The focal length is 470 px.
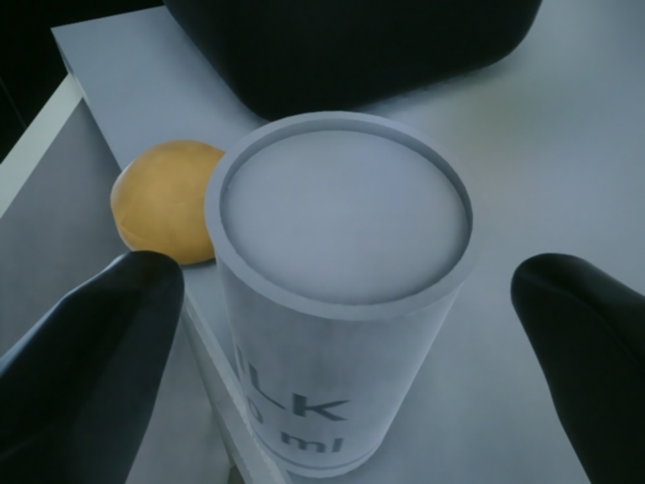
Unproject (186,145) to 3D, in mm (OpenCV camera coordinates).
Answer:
(-55, -39, 191)

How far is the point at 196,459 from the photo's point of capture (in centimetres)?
70.3

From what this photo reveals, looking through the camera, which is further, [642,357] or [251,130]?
[251,130]

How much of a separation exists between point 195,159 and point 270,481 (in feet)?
2.233

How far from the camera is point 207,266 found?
194 mm

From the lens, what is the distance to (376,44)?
0.210 metres

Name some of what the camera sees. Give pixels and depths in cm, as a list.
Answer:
- grey tin [327,295]: 7.4 cm

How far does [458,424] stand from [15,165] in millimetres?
247

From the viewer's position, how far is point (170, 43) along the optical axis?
0.979ft

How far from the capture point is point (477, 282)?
0.644 ft

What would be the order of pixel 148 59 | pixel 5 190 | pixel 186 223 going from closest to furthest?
pixel 186 223
pixel 5 190
pixel 148 59

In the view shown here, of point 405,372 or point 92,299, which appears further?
point 405,372

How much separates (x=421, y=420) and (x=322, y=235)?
0.344 ft

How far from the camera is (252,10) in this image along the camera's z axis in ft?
0.619

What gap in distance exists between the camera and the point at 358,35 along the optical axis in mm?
202

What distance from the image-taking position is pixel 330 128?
9.8 cm

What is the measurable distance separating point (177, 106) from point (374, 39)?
0.115 m

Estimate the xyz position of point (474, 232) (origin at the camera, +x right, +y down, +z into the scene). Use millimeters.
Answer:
(26, -2, 79)
